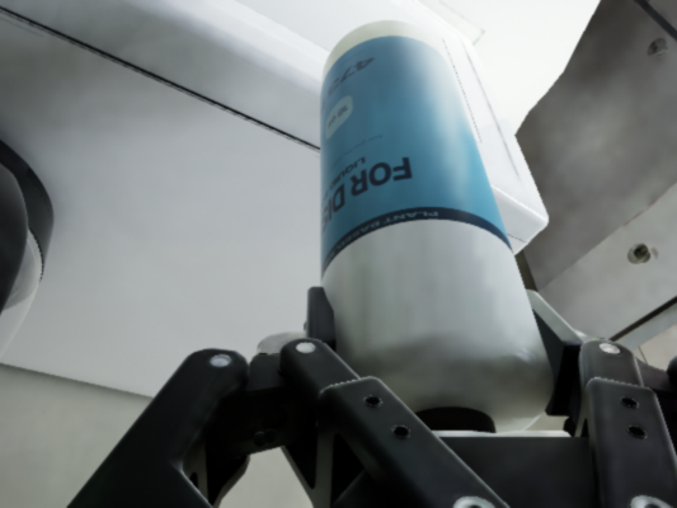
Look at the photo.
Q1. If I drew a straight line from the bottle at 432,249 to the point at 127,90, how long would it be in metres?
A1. As the crow flies, the bottle at 432,249 to the point at 127,90 is 0.235 m.

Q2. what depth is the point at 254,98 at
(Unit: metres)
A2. The depth at the point at 254,98 is 0.310 m.

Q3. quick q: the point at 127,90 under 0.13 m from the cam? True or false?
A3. false

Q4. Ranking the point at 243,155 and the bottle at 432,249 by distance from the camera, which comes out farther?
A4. Of the point at 243,155 and the bottle at 432,249, the more remote from the camera is the point at 243,155.

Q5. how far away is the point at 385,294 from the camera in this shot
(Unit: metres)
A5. In camera coordinates, the point at 385,294 has a depth of 0.133 m.

